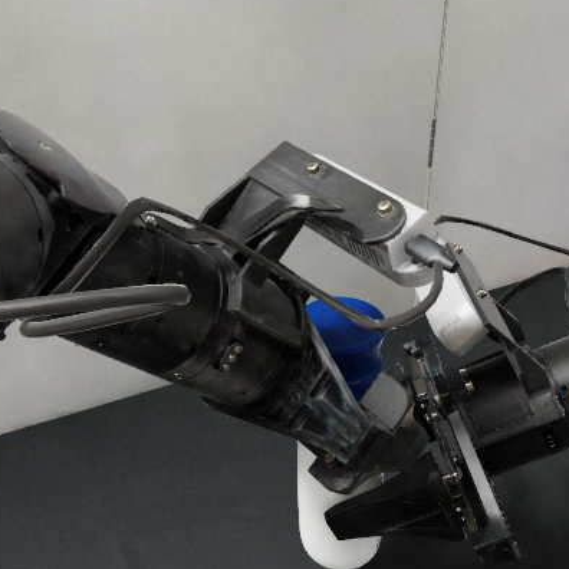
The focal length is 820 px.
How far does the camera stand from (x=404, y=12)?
632mm

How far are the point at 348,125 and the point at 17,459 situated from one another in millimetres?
374

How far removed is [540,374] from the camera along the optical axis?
425 mm

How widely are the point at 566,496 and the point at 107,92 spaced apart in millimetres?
439

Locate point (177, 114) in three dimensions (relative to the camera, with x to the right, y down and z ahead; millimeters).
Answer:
(-77, -122, 596)

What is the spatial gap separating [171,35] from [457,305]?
0.284 metres

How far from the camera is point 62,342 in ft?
2.155

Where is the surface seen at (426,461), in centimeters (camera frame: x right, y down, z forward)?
(7.4, 9.3, 43.3)

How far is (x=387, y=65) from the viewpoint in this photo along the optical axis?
0.650m

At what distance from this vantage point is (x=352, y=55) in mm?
632

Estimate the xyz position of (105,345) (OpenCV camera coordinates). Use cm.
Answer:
(-6.8, 2.3, 31.1)

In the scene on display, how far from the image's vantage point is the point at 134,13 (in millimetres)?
546

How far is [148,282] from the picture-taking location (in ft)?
0.987

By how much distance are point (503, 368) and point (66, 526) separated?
0.337m

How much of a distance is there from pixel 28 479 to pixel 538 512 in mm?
384

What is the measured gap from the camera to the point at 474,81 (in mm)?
694

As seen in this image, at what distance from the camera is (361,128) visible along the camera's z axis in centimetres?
67.1

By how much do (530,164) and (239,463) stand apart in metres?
0.385
